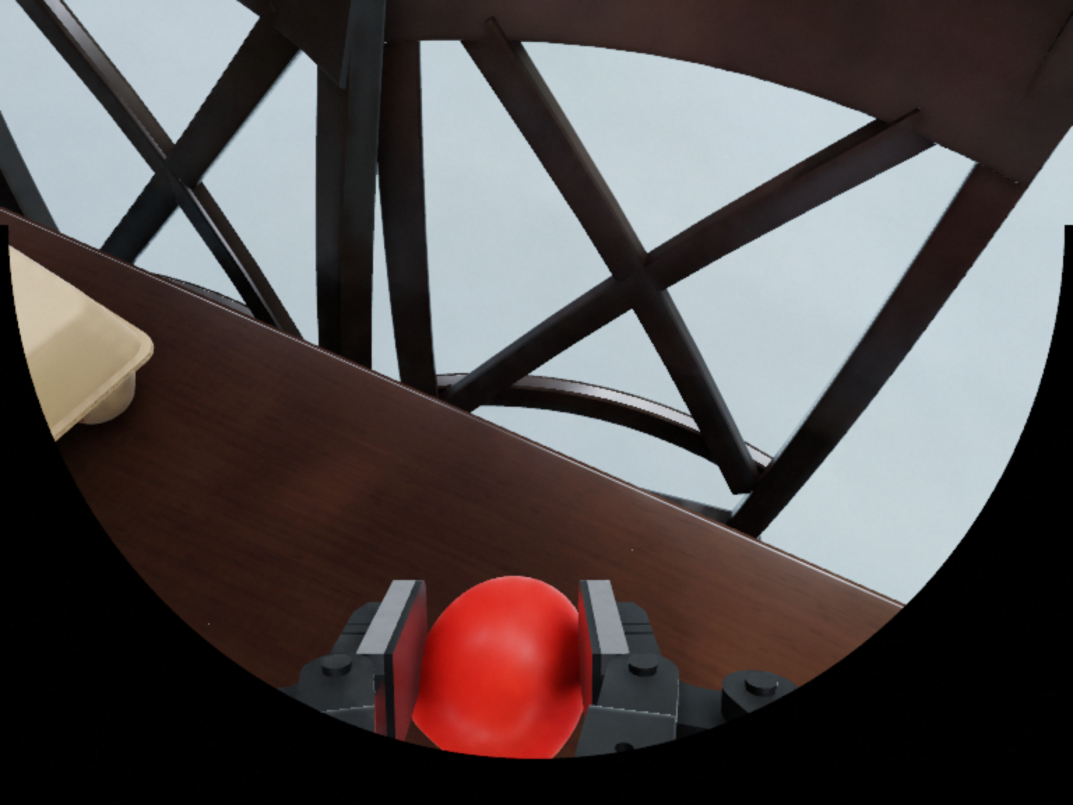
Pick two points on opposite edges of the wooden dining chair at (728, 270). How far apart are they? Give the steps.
Actual span ≈ 38.2 cm
Edges: (387, 270), (969, 270)
Span in pixels = 969 - 387 = 582 px
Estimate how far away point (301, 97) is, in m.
1.635
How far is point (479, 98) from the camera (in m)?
1.677
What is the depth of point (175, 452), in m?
0.359
